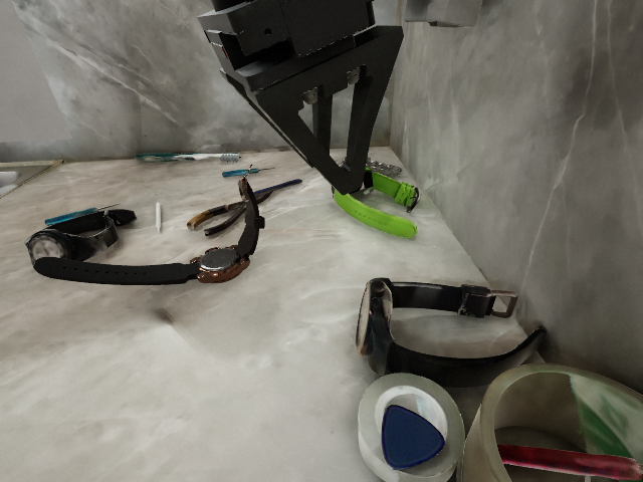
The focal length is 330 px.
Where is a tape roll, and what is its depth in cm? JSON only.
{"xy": [410, 387], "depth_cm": 17.9}
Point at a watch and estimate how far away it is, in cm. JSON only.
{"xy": [232, 259], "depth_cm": 29.4}
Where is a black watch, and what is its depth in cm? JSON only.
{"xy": [375, 292], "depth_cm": 19.4}
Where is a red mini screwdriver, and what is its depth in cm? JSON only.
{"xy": [627, 468], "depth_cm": 12.8}
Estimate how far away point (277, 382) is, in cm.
20.6
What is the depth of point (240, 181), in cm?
28.3
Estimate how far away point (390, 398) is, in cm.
17.4
